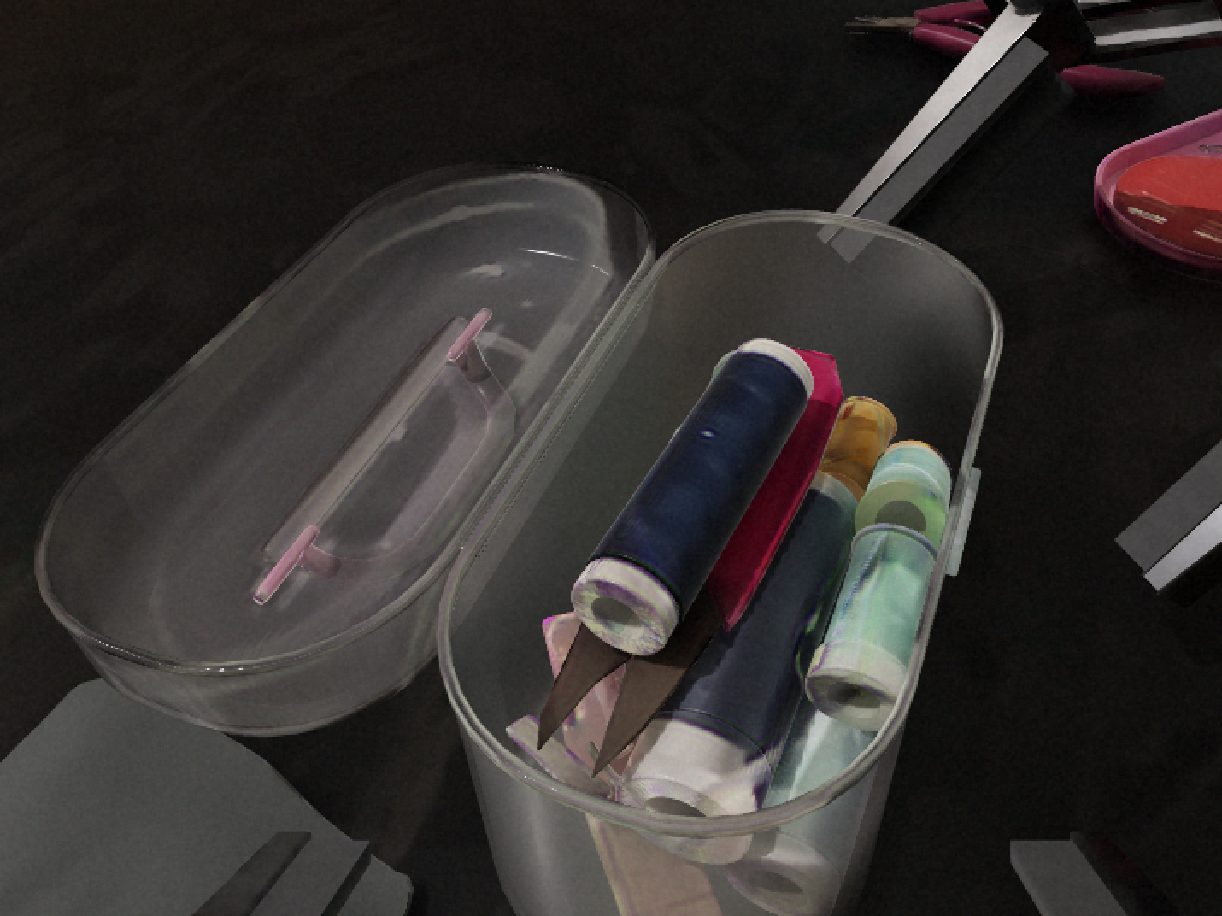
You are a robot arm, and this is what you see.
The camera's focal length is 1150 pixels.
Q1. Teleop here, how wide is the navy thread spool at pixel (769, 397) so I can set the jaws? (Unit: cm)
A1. 1.6 cm.

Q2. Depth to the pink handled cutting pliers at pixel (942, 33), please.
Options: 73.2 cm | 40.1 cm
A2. 40.1 cm

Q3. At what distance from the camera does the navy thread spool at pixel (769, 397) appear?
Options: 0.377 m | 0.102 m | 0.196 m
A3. 0.196 m

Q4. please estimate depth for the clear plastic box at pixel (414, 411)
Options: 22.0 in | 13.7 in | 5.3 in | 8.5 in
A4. 8.5 in

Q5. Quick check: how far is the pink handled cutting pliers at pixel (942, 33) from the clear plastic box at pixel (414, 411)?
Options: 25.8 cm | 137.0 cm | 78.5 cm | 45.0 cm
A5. 25.8 cm

